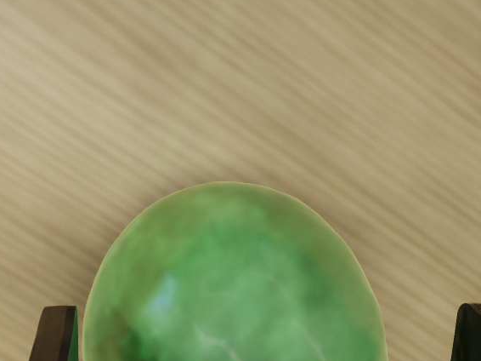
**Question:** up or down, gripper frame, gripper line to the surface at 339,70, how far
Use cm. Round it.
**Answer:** 5 centimeters up.

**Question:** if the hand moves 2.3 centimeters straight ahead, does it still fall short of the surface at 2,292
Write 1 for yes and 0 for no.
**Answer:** 1

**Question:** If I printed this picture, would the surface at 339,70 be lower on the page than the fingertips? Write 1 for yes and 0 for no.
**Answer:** 0.

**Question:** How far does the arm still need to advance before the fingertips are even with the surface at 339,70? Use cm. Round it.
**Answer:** Approx. 5 centimeters.

